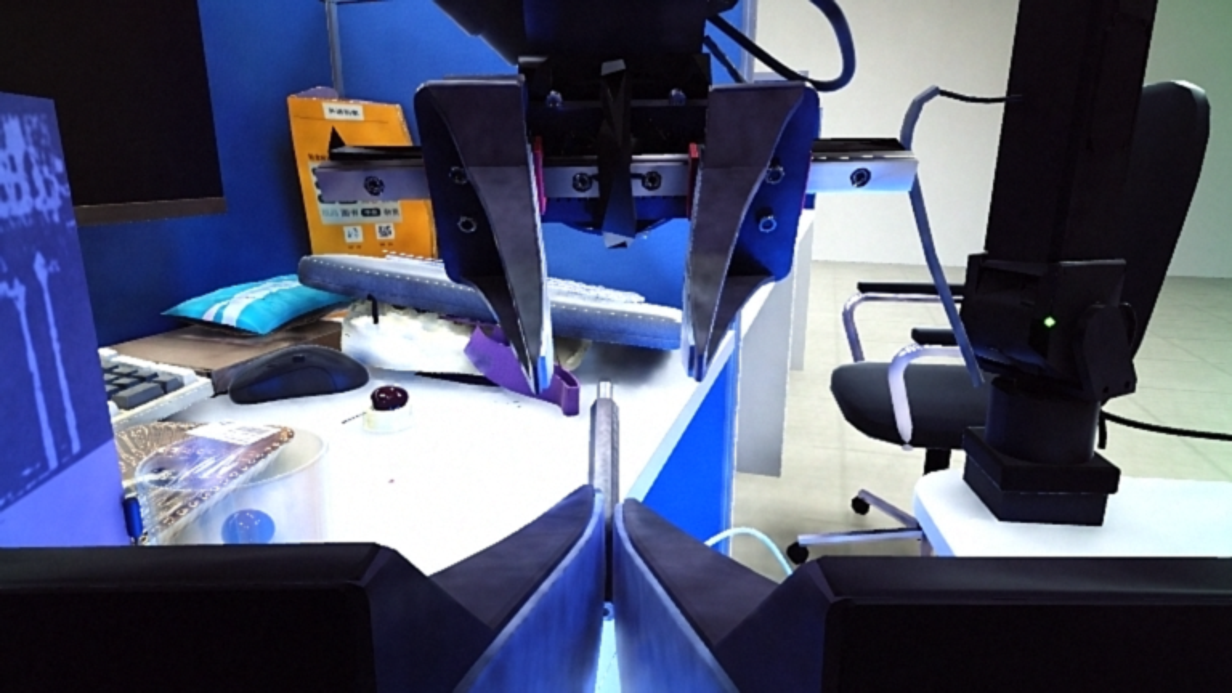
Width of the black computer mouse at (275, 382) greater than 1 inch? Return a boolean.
True
